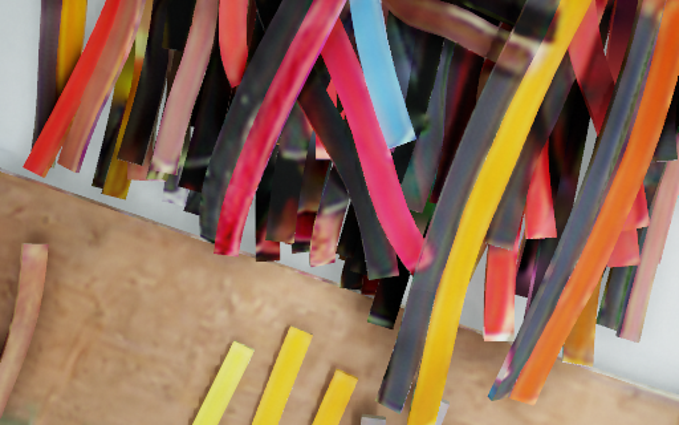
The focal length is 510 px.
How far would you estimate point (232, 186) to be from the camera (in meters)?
0.161

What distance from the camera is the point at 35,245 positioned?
18.3 centimetres

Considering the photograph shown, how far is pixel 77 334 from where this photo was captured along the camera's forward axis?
18.8cm

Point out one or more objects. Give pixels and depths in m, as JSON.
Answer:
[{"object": "yellow strip", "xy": [212, 412], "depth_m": 0.184}, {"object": "saffron strip", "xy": [337, 395], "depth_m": 0.182}]

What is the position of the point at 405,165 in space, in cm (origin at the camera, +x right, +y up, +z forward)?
(2.1, 1.5, 16.0)

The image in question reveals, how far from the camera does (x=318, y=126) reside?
6.07 inches

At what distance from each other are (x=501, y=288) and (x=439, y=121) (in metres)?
0.056

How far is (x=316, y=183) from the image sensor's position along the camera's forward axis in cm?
17.3

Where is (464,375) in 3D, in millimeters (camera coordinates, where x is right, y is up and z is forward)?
(45, -59, 184)

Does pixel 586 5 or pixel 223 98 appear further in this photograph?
pixel 223 98

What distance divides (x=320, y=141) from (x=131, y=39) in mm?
83

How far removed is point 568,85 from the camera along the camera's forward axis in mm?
158

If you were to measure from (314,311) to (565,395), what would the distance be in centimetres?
9.5

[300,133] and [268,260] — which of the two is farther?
[268,260]

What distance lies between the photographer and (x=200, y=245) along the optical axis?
187 mm

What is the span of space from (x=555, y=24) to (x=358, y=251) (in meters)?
0.088

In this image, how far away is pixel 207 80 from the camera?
0.555 feet
